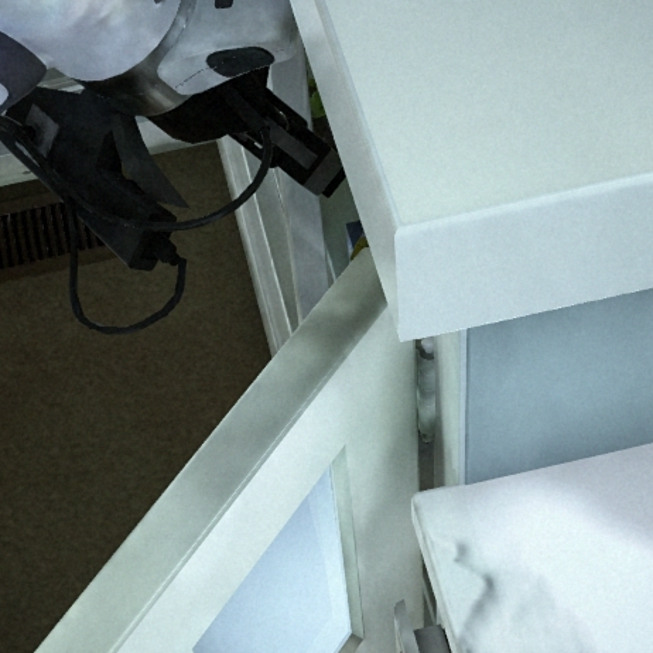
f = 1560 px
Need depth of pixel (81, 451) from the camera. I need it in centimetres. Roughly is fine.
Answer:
About 176 cm.
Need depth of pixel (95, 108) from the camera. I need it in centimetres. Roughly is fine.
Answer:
About 84 cm.
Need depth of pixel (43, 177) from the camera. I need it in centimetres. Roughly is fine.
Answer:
About 85 cm.
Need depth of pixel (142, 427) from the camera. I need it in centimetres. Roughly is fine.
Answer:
About 177 cm.
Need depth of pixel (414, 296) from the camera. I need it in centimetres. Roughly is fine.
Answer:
About 54 cm.
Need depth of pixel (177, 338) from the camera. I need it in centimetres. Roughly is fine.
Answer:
About 184 cm.
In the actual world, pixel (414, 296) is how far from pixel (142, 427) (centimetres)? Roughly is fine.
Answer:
Just about 126 cm.
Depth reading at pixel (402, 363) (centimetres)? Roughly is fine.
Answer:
Approximately 68 cm.
